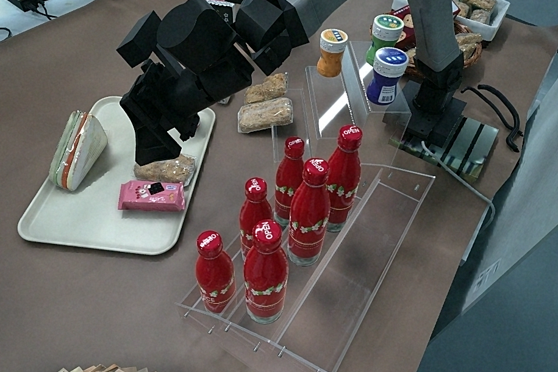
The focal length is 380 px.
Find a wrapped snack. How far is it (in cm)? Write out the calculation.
Location: (257, 95)
Opposite edges: (245, 94), (288, 82)
Apparent size = sqrt((288 - 245)^2 + (94 - 82)^2) = 45 px
Actual size: about 10.5 cm
Distance = focal length * actual size / apparent size = 380 * 10.5 / 45 = 88.7 cm
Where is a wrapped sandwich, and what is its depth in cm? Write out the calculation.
Location: (76, 140)
Opposite edges: (63, 188), (94, 115)
Apparent size = sqrt((94 - 63)^2 + (188 - 115)^2) = 79 px
Actual size: about 14.1 cm
Distance = focal length * actual size / apparent size = 380 * 14.1 / 79 = 67.8 cm
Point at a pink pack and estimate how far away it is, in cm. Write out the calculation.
Location: (154, 197)
Opposite edges: (119, 195), (184, 197)
Apparent size = sqrt((184 - 119)^2 + (197 - 195)^2) = 65 px
Actual size: about 11.9 cm
Distance = focal length * actual size / apparent size = 380 * 11.9 / 65 = 69.6 cm
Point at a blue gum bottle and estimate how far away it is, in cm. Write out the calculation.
Location: (385, 96)
Opposite edges: (369, 83), (396, 91)
Apparent size = sqrt((396 - 369)^2 + (91 - 83)^2) = 28 px
Actual size: about 4.9 cm
Distance = focal length * actual size / apparent size = 380 * 4.9 / 28 = 66.5 cm
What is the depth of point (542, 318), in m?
1.390
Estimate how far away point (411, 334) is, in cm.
57.4
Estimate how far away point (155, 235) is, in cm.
65.0
